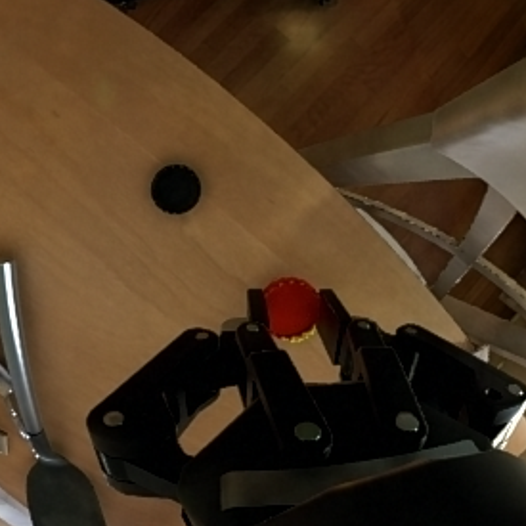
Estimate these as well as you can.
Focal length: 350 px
gripper pushed 8 cm where it points... still short of the spatula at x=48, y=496? Return JSON.
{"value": false}

By how much, and which way, is the spatula off to the side of the gripper (centimetres)? Return JSON. Use signs: + is right.
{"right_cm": -24.0}

In the picture from the camera on the wrist, what's the up/down difference between the spatula and the gripper's direction line (centimetres)? Return JSON. Use signs: + is down.
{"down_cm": 25.7}

